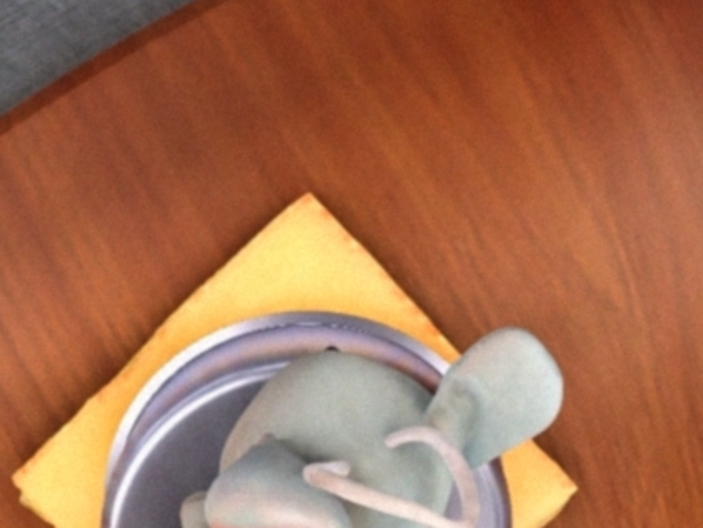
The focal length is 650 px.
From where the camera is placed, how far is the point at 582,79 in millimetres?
163

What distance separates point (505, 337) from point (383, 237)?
0.066 metres

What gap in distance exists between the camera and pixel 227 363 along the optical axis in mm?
122

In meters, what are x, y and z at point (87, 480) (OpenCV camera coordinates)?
(-0.064, 0.052, 0.143)

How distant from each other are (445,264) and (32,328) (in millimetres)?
104

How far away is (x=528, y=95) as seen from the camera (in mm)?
161

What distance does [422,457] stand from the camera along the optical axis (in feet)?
0.295

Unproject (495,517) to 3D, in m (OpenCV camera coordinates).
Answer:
(0.031, 0.052, 0.126)

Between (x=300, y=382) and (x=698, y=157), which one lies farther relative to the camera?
(x=698, y=157)

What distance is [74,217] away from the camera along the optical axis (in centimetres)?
14.8

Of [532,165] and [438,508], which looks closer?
[438,508]

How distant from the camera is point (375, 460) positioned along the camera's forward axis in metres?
0.085

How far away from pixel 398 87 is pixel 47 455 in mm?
125

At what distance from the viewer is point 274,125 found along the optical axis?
0.504 ft

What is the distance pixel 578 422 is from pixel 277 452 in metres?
0.113

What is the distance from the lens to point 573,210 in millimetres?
163

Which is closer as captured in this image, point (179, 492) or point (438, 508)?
point (438, 508)

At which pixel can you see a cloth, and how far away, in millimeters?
(304, 240), 148 millimeters
